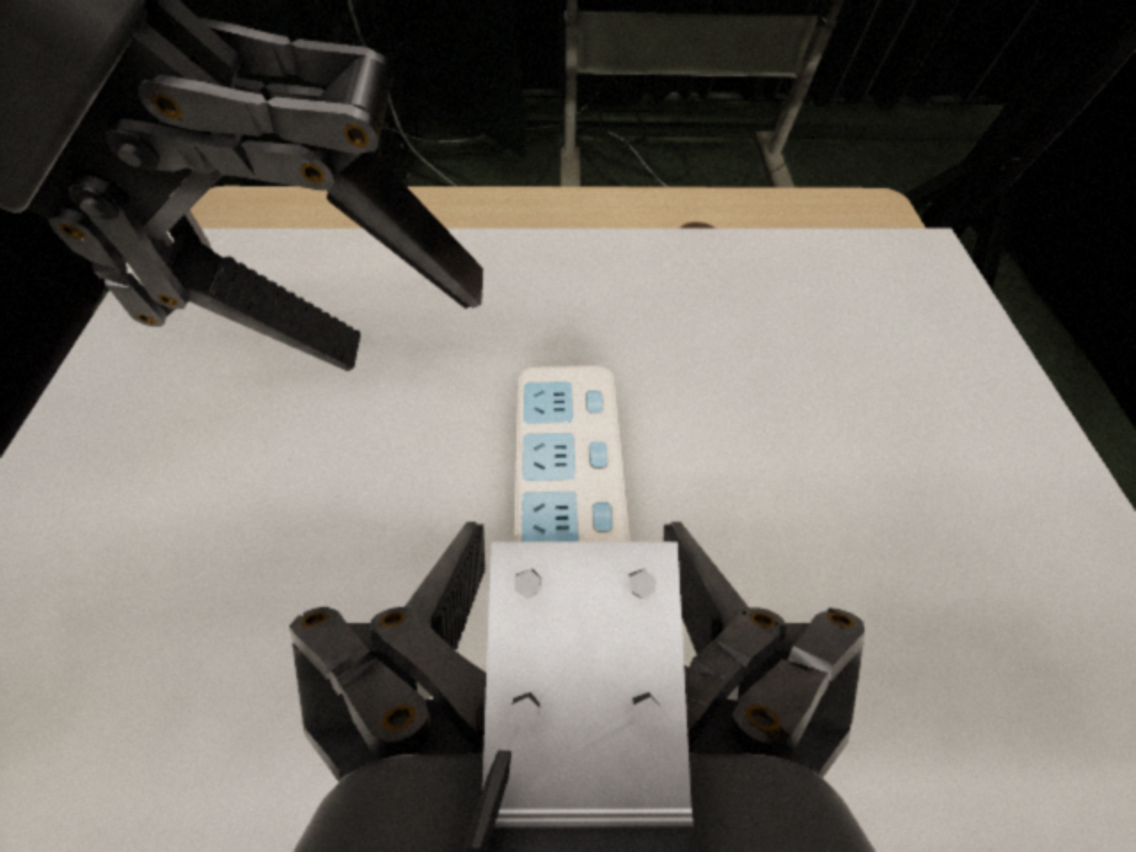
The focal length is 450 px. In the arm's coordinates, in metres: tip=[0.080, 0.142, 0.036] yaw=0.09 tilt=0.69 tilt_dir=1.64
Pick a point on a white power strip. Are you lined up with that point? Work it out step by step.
White power strip: pixel (568, 416)
Going straight down, the gripper lands at: (570, 566)
Offset right in the image ~ 0.000 m
Offset up in the image ~ 0.100 m
Image right, in the arm's axes = (cos(yaw), sin(yaw)) = (cos(0.09), sin(0.09)) = (0.996, 0.090)
Image up, in the arm's axes = (-sin(yaw), cos(yaw)) = (-0.090, 0.996)
Move = offset right * image right + offset up * image up = 0.000 * (0.996, 0.090) + 0.100 * (-0.090, 0.996) = (-0.009, 0.100) m
Goal = tip + move = (0.080, 0.142) + (-0.009, 0.100) = (0.071, 0.242) m
Distance to move = sqrt((-0.009)**2 + 0.100**2) = 0.100 m
Lined up (within 0.02 m)? 0.100 >= 0.02, so no
